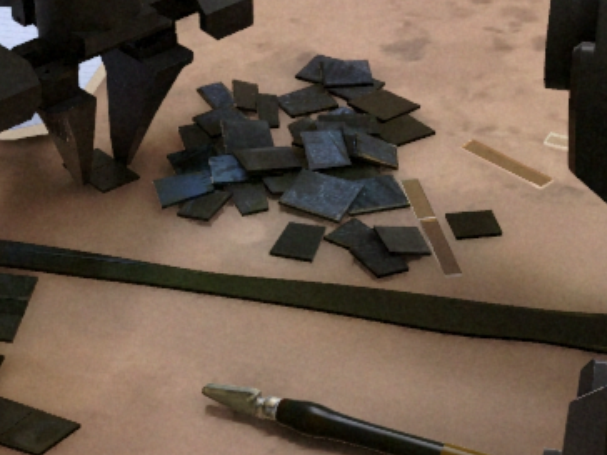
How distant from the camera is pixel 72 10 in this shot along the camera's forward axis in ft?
3.275

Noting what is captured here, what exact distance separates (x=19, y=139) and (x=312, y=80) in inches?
7.10

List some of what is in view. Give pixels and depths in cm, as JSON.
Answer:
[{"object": "long dark strip", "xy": [356, 299], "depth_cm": 98.7}]

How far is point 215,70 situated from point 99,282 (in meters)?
0.223

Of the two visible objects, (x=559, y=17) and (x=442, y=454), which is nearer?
(x=559, y=17)

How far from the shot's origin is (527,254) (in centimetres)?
102.4

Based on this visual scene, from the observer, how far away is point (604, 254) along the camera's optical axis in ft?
3.361

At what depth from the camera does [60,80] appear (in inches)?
39.70

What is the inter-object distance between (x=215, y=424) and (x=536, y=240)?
22.1 centimetres

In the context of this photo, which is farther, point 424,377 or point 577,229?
point 577,229

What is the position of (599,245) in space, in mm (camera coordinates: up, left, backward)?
(-9, -155, -1031)

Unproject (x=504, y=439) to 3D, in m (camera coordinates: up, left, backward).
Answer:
(-0.097, -0.092, -0.904)

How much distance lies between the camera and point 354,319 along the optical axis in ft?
3.210

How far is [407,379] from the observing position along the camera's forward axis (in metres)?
0.940

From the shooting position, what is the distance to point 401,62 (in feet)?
3.900

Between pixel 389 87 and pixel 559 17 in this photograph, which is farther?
pixel 389 87

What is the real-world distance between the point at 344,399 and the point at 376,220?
0.492ft

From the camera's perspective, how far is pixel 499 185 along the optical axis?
3.534 ft
